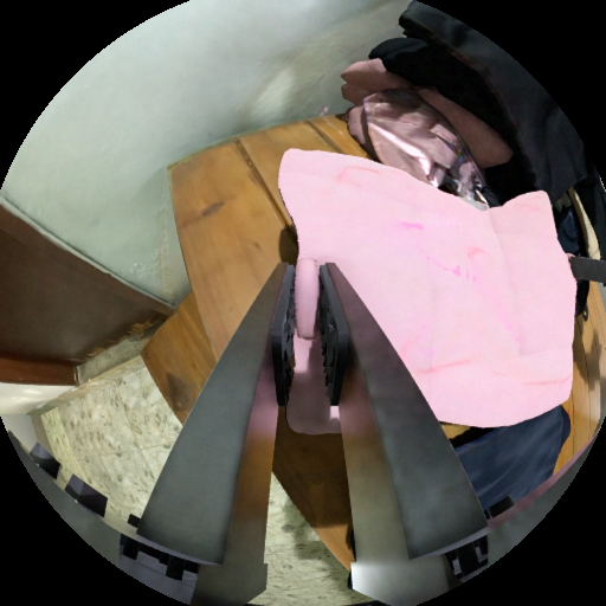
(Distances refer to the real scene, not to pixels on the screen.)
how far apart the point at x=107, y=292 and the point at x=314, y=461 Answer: approximately 26.6 inches
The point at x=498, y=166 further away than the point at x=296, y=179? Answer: yes
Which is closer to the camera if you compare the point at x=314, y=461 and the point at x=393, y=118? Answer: the point at x=314, y=461
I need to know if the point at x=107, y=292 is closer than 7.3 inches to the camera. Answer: no
